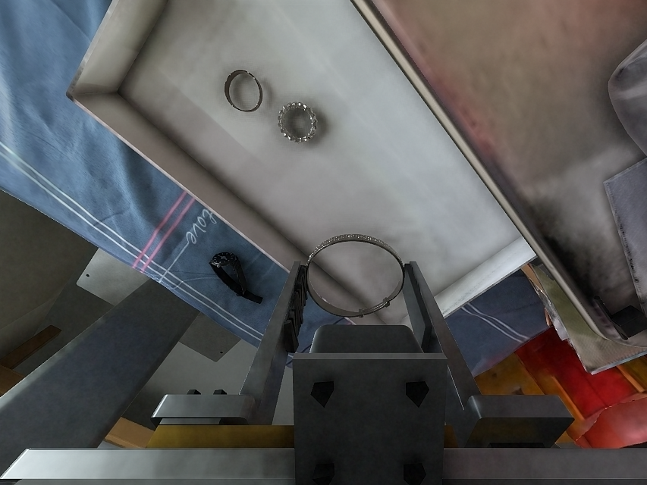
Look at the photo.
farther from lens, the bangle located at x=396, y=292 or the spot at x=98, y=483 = bangle located at x=396, y=292
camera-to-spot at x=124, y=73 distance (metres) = 0.152
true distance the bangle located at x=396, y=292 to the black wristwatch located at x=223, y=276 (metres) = 0.358
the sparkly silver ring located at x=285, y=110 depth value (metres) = 0.146
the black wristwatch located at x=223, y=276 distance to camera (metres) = 0.444
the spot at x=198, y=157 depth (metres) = 0.169
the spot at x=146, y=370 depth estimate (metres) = 0.549
